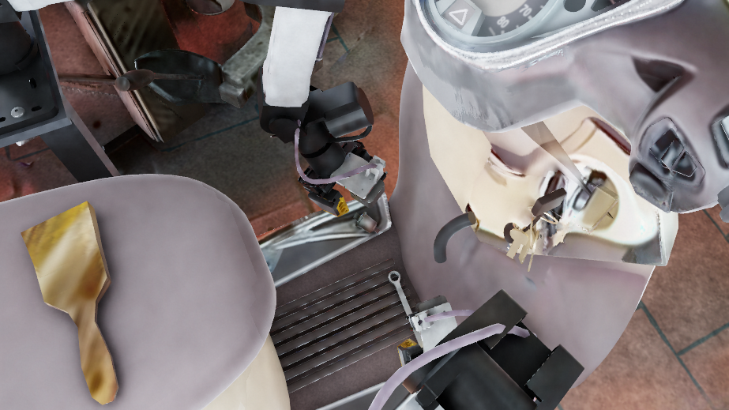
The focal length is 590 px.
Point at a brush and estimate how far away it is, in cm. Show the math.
Location: (64, 254)
Edge pixels: (55, 215), (116, 394)
Size in pixels = √((116 − 55)² + (394 − 215)²) = 189 px
Physical size ≈ 16.9 cm
Distance from the camera = focal length × physical size ÷ size in pixels = 590 × 16.9 ÷ 189 = 52.8 cm
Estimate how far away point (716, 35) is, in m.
0.32
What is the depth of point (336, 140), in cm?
86.7
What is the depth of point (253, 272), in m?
0.56
